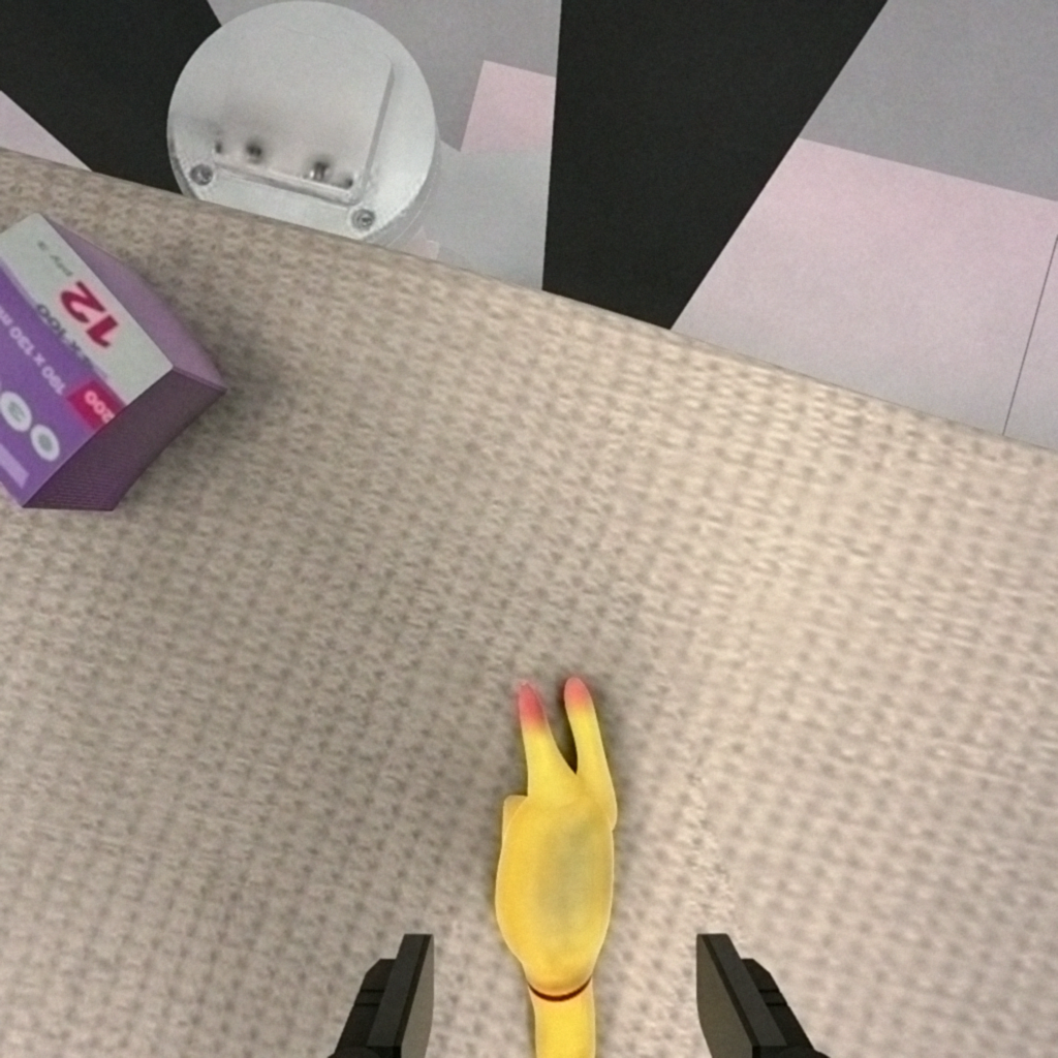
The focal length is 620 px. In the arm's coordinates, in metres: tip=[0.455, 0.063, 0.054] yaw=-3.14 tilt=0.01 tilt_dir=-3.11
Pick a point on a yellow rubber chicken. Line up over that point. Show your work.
Yellow rubber chicken: at (578, 869)
Where the gripper would land: (555, 873)
Gap right in the picture ≈ 0.008 m
Gap up in the picture ≈ 0.001 m
Picture right, in the arm's axes = (cos(yaw), sin(yaw)) = (cos(-3.14), sin(-3.14)) = (-1.000, -0.002)
Picture up, in the arm's axes = (-sin(yaw), cos(yaw)) = (0.002, -1.000)
Move = gap right × picture right + gap up × picture up = 0.008 × (-1.000, -0.002) + 0.001 × (0.002, -1.000) = (-0.008, -0.001) m
New position = tip + move = (0.455, 0.063) + (-0.008, -0.001) = (0.447, 0.062) m
Distance to move = √((-0.008)² + (-0.001)²) = 0.008 m
Lined up before moving (within 0.02 m)? 0.008 < 0.02, so yes
